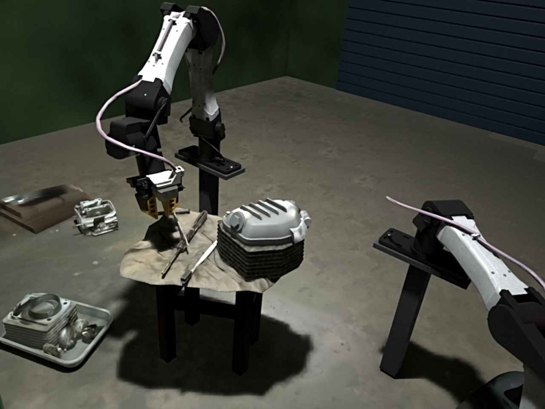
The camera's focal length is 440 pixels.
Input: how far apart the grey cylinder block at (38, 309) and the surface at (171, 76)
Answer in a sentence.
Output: Taking depth into account, the grey cylinder block at (38, 309) and the surface at (171, 76) are 68 cm apart.
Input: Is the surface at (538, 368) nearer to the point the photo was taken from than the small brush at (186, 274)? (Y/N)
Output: Y
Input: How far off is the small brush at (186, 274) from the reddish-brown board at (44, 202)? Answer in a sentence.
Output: The real-world distance between the reddish-brown board at (44, 202) and the small brush at (186, 274) is approximately 102 cm.
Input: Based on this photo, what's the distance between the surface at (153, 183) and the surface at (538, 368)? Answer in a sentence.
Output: The actual distance between the surface at (153, 183) and the surface at (538, 368) is close to 72 cm.
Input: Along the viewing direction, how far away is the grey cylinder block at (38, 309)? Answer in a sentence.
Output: The estimated depth of the grey cylinder block at (38, 309) from the camera is 113 cm.
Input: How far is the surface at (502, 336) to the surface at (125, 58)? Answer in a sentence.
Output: The actual distance between the surface at (502, 336) and the surface at (125, 58) is close to 241 cm.
